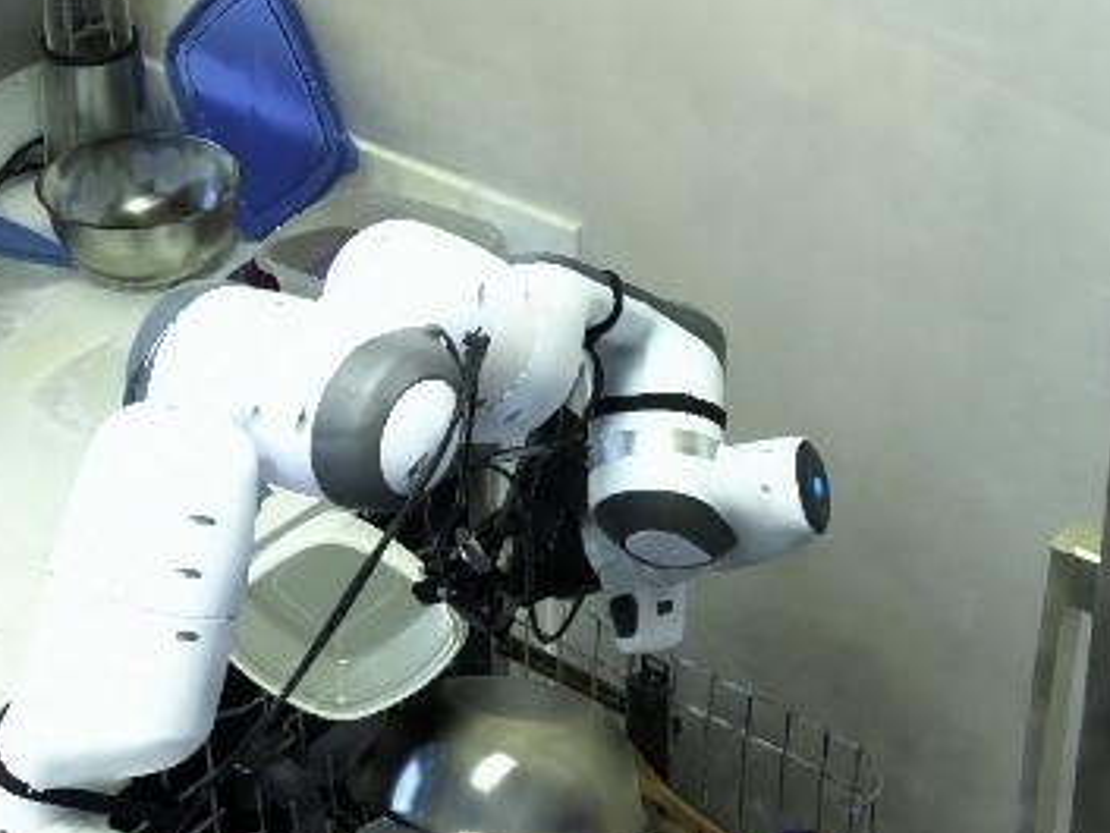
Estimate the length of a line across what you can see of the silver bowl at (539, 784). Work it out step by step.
Physical size ≈ 23.5 cm
Edges: (374, 750), (637, 777)
Size in pixels = √((637 - 374)² + (777 - 750)²) = 264 px
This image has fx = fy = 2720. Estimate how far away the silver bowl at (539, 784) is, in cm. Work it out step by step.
Distance = focal length · physical size / size in pixels = 2720 · 23.5 / 264 = 242.1 cm
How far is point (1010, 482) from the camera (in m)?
2.247
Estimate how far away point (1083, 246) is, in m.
2.092
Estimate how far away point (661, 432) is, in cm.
185.8
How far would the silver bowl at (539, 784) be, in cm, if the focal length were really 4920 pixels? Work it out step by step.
Distance = focal length · physical size / size in pixels = 4920 · 23.5 / 264 = 438.0 cm
